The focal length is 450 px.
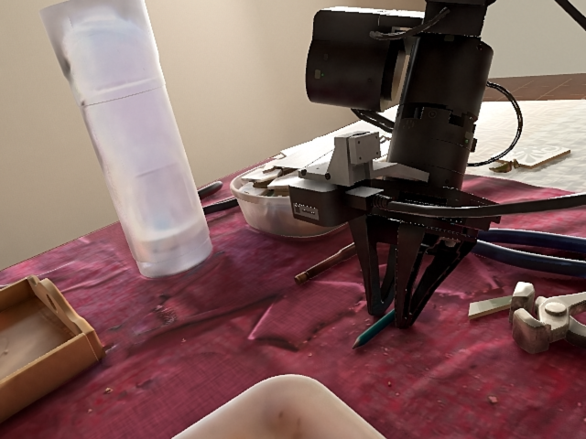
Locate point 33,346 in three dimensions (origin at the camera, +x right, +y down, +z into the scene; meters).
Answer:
(-0.236, 0.115, 0.405)

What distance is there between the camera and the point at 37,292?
1.581 ft

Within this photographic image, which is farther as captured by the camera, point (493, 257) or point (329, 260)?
point (329, 260)

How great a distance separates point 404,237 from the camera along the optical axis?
0.972 feet

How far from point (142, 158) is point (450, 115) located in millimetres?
281

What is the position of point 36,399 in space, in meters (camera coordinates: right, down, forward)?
(-0.198, 0.139, 0.343)

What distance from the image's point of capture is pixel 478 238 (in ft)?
1.312

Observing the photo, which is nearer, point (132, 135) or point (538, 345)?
point (538, 345)

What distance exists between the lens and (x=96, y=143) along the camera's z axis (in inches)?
16.86

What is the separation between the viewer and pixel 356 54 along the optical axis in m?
0.318

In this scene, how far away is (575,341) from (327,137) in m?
0.395

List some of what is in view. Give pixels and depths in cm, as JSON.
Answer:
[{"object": "white cylinder", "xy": [117, 42], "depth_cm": 38.7}, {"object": "tile shard", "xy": [477, 308], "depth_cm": 32.4}, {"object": "green pencil", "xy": [372, 332], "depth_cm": 32.4}, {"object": "blue handled running pliers", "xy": [540, 264], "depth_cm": 34.2}]

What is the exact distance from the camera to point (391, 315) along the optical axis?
335mm

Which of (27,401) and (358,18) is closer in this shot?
(358,18)

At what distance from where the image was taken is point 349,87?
1.072 feet

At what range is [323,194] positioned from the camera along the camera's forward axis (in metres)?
0.263

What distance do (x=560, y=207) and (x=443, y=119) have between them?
12.3 centimetres

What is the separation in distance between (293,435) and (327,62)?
24.9cm
